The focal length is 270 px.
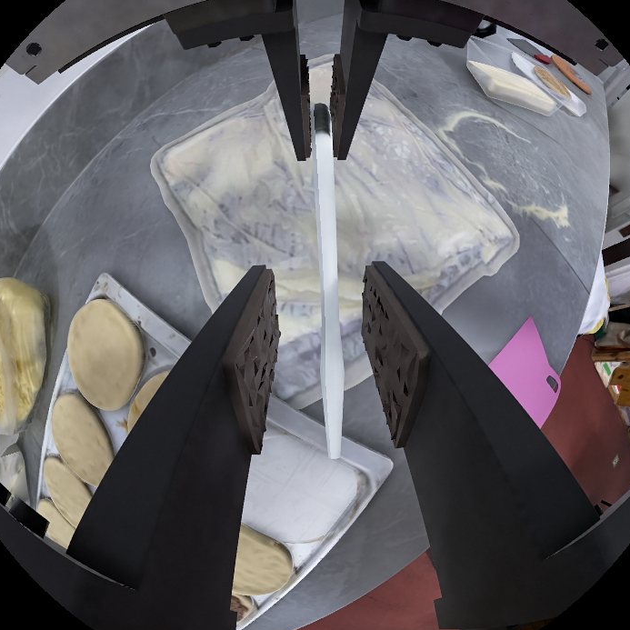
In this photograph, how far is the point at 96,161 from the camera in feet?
0.79

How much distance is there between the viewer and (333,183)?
0.09 m

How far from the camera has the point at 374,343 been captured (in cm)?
6.8

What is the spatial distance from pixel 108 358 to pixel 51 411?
0.13 metres

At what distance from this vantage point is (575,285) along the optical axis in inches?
8.26

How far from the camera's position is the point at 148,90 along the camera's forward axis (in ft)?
0.73

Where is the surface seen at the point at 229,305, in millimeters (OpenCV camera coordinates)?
(-17, -2, 54)

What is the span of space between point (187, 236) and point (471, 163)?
0.988ft

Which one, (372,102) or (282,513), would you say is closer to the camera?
(282,513)

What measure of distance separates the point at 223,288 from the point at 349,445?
15.5 centimetres

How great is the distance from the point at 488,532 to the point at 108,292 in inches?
11.05

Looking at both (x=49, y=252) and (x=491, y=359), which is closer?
(x=491, y=359)

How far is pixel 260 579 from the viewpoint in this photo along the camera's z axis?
160 millimetres

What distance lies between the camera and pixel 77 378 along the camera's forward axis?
191 millimetres

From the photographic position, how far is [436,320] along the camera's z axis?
0.148 ft

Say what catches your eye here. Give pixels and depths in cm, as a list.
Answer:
- long white utensil (318, 121): 9.5 cm

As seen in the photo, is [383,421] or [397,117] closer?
[383,421]

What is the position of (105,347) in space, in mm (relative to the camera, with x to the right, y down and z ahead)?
(-187, 31, 192)
